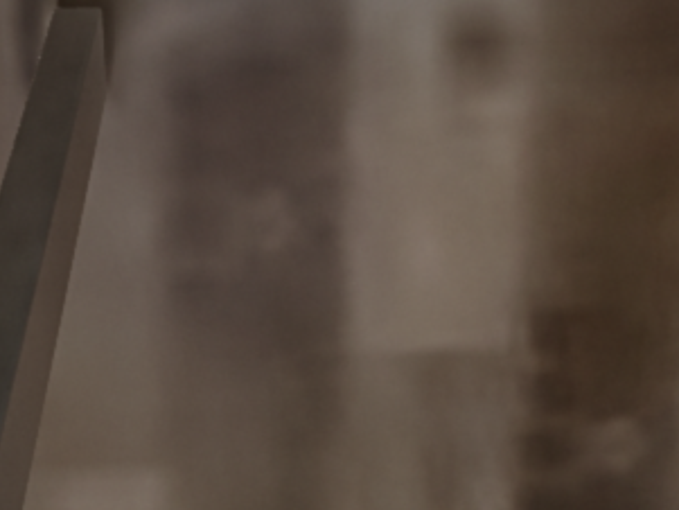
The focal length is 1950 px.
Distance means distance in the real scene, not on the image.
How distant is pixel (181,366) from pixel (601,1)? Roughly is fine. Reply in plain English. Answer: Straight line: 31 cm.
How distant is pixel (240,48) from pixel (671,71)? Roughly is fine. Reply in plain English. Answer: Straight line: 23 cm.
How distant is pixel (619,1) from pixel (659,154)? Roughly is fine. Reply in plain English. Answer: Straight line: 9 cm.
